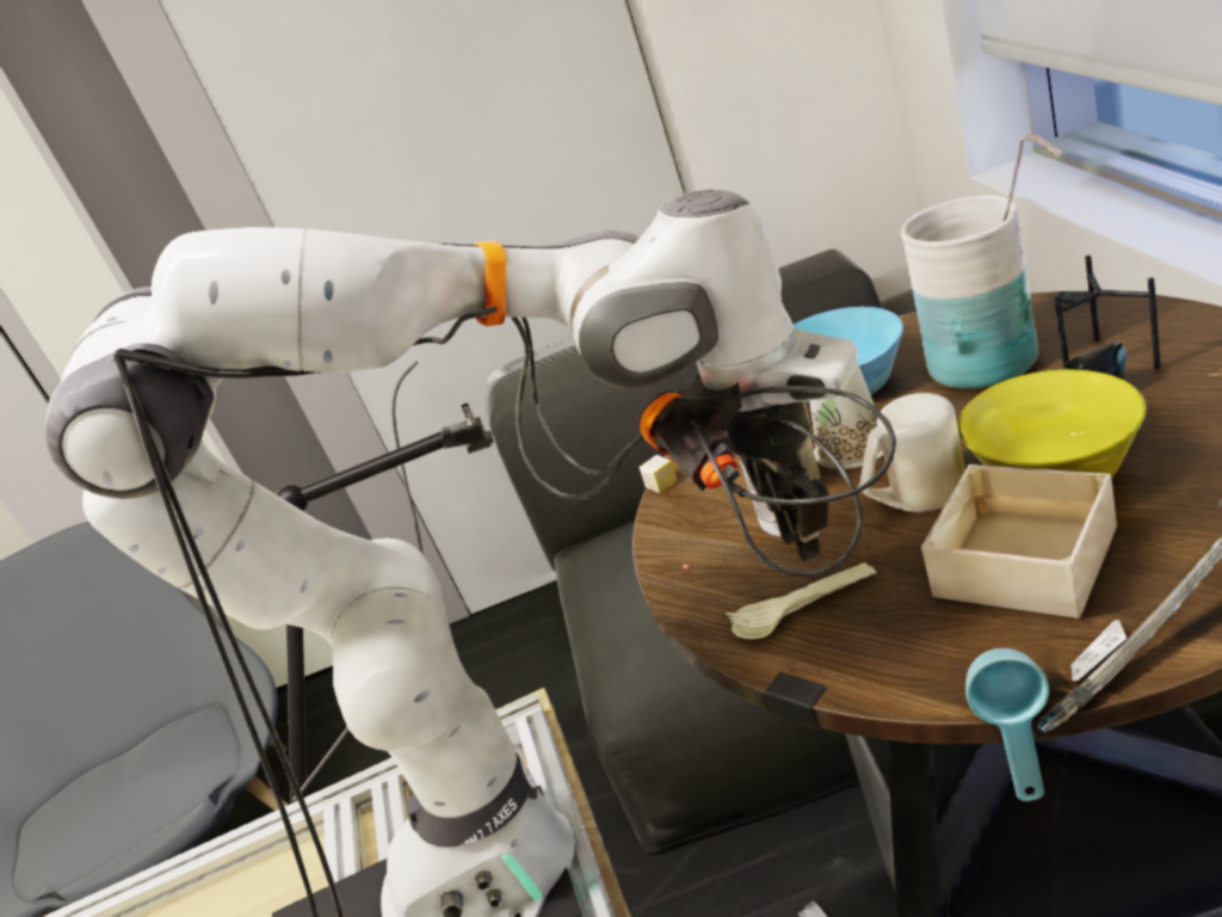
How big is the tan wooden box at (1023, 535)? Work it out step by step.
True size ≈ 15.3 cm
Endpoints: (934, 522), (1108, 548)
Apparent size = √((1108 - 934)² + (548 - 522)²) = 176 px
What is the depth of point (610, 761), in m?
2.015
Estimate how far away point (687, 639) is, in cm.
107.1
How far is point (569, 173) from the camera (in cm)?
257.1
